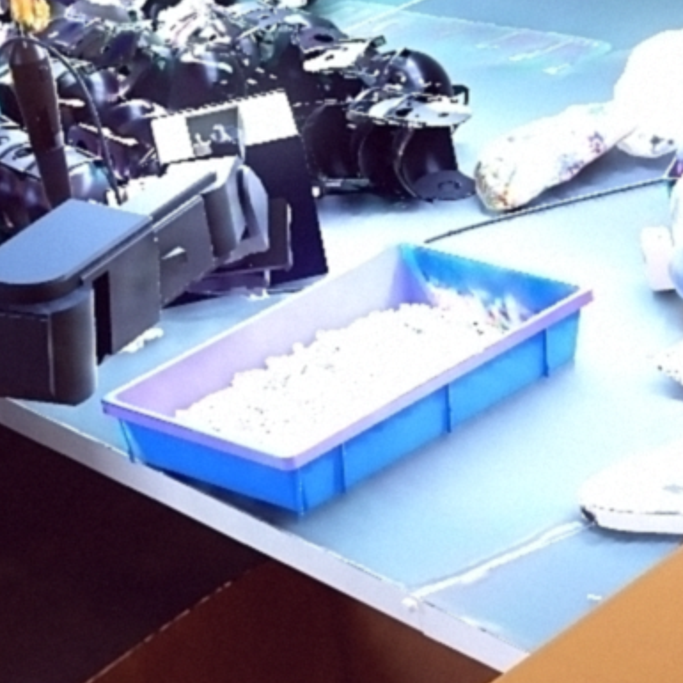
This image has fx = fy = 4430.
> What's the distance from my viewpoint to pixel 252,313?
13 ft
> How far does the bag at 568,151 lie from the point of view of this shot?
14 ft
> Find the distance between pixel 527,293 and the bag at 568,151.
1 ft
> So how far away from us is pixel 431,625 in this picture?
11 ft
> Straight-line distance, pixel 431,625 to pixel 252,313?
2 ft
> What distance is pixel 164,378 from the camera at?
13 ft
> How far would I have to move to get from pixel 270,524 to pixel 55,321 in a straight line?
1 ft
